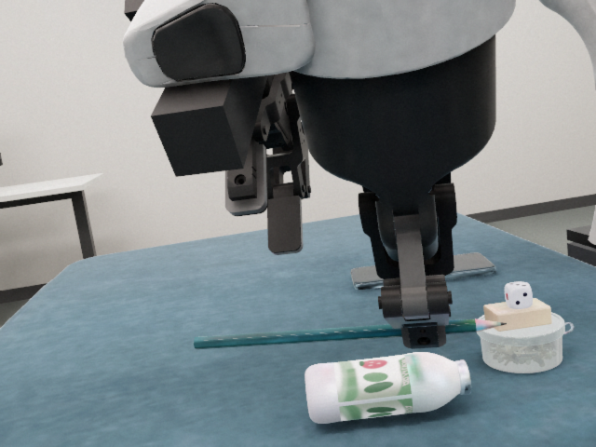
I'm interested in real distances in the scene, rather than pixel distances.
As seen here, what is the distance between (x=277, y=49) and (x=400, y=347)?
392 mm

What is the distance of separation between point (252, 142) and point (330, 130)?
120mm

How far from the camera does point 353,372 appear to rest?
1.351 ft

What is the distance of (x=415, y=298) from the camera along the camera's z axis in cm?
22.7

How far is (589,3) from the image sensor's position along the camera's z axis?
2.264 ft

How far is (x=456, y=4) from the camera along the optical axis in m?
0.178

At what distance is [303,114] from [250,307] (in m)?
0.497

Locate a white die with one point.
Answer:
(516, 291)

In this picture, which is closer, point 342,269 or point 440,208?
point 440,208

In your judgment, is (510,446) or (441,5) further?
(510,446)

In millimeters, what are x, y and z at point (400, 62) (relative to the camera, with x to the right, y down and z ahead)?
(31, -48, 185)

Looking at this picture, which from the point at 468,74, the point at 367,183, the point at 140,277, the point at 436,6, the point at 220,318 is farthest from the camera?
the point at 140,277

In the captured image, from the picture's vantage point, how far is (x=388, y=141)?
211 millimetres

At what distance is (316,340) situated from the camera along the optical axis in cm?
33.9

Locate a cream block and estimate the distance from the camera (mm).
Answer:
[529,317], 464 mm

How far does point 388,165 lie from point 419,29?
53 millimetres

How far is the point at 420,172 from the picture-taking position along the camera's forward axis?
219 millimetres

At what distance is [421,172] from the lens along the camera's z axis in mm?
219

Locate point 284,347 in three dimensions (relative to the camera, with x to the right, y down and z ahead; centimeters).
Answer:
(-1.2, 11.4, 57.2)

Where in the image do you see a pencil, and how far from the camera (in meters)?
(343,332), 0.335 meters
